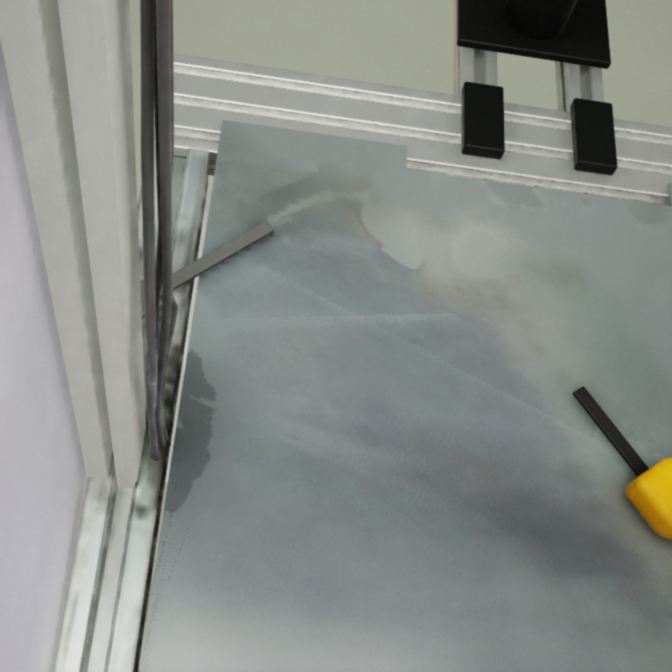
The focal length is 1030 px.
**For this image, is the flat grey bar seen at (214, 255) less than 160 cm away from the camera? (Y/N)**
Y

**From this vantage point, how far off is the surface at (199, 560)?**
The surface at (199, 560) sits about 61.8 cm away.

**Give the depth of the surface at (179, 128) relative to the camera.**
Maybe 76.8 cm.

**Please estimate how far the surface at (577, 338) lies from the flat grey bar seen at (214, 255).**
Around 26.2 cm.

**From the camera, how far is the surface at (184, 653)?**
The depth is 59.2 cm.

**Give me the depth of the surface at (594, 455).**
68.9 cm.

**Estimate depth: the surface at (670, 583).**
65.6 cm.

